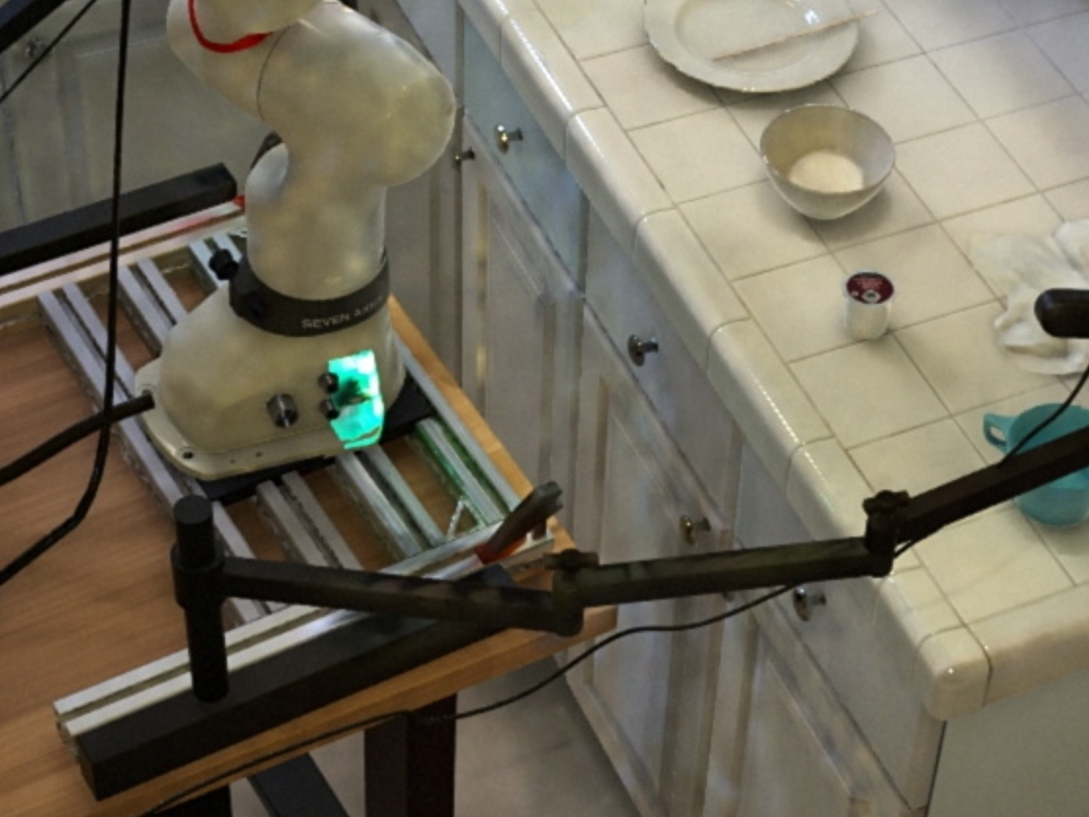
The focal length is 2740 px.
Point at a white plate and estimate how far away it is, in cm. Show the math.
Location: (706, 26)
Edges: (642, 24), (857, 24)
Size in pixels = 857 - 642 = 215 px
Physical size ≈ 21.3 cm
Distance from the camera = focal length * physical size / size in pixels = 2740 * 21.3 / 215 = 271.5 cm
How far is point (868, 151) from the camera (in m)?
2.551
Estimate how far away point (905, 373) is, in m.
2.398
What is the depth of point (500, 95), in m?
2.812
